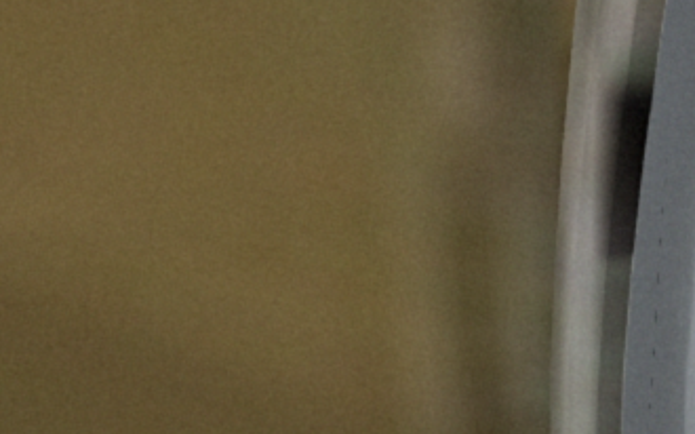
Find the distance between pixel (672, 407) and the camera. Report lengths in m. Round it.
0.07 meters.

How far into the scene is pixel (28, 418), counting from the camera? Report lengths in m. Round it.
0.06 meters.

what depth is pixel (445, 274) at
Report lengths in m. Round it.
0.06 meters.

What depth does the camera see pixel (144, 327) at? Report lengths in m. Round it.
0.06 meters.

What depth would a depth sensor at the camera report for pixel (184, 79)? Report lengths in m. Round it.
0.05 meters.

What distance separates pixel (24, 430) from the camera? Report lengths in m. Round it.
0.06 meters.

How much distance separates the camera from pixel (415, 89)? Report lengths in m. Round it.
0.05 meters.

